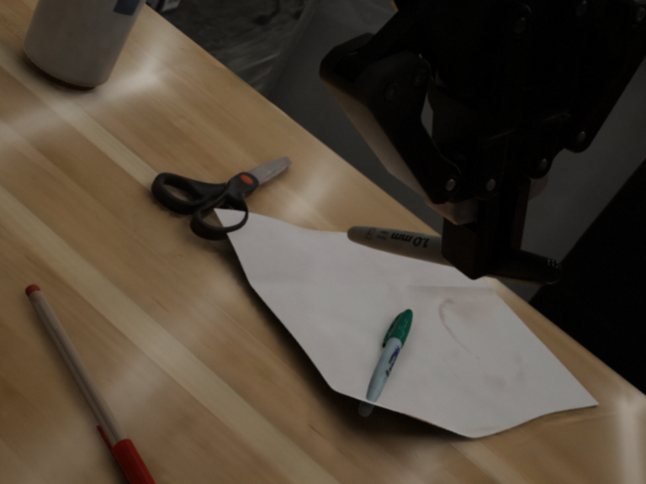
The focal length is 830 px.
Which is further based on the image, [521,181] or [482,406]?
[482,406]

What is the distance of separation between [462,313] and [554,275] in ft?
1.35

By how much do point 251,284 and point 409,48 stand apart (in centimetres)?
32.6

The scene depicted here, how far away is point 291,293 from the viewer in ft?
1.86

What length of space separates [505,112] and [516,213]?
0.172 feet

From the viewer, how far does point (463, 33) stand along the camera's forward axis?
246mm

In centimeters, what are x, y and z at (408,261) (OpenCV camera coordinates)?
(7.3, 1.7, 71.6)

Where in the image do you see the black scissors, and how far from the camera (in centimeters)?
(243, 181), 64.5 centimeters

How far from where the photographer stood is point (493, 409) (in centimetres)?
59.6

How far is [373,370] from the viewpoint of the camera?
0.55 meters

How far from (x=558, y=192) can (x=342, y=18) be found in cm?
87.6

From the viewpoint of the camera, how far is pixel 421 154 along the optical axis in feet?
0.84

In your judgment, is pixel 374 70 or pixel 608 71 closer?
pixel 374 70

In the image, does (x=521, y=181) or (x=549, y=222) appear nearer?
(x=521, y=181)

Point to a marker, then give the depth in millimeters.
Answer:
(413,242), 351 millimeters

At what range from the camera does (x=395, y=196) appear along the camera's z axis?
6.362ft

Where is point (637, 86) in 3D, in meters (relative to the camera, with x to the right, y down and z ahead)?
(0.562, -0.278, 1.492)

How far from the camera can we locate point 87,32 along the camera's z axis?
61.3 cm

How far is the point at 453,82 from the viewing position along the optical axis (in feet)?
0.85

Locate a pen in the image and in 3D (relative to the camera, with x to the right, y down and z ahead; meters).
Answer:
(38,300), at (-0.148, 0.030, 0.432)
